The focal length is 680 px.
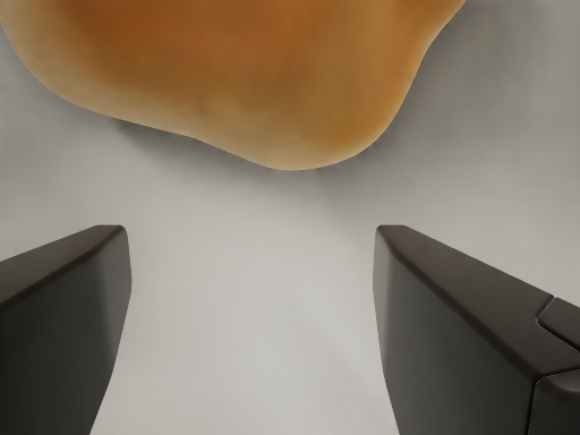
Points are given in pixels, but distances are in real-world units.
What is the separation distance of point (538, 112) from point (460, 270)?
92 millimetres

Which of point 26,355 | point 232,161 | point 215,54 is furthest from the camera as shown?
point 232,161

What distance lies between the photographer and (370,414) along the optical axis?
0.532ft

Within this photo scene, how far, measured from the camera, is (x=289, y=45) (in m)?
0.108

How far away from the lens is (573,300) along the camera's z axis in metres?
0.161

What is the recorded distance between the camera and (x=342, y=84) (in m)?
0.111

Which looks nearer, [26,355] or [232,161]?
[26,355]

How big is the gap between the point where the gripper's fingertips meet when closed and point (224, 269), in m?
0.055

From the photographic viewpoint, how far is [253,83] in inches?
4.31

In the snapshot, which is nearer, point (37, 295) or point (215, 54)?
point (37, 295)

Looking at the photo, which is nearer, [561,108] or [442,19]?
[442,19]

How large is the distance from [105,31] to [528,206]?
100mm

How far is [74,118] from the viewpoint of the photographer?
0.146 meters

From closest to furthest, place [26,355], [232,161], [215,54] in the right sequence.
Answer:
[26,355], [215,54], [232,161]

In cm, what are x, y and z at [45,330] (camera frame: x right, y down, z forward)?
(-2.5, 1.2, 7.0)

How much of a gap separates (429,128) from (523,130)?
2.1 cm

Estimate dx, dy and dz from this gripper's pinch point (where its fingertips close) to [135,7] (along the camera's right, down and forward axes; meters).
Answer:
(-0.018, -0.039, 0.005)

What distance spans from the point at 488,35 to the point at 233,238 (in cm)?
7.1

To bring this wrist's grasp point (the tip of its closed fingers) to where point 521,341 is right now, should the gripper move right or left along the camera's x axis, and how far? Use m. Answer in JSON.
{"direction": "right", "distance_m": 0.024}

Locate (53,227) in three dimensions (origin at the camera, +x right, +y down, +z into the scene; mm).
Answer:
(-52, 2, 149)

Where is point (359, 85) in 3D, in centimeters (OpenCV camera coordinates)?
(1.1, -2.2, 11.1)

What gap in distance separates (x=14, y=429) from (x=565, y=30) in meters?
0.136

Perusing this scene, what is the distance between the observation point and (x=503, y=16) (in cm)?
14.8

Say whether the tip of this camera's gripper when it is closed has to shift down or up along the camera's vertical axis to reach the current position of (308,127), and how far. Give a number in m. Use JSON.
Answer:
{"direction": "up", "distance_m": 0.022}

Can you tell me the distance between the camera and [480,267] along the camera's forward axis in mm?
74

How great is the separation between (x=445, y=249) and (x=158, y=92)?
0.185ft

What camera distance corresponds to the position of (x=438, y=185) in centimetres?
15.4
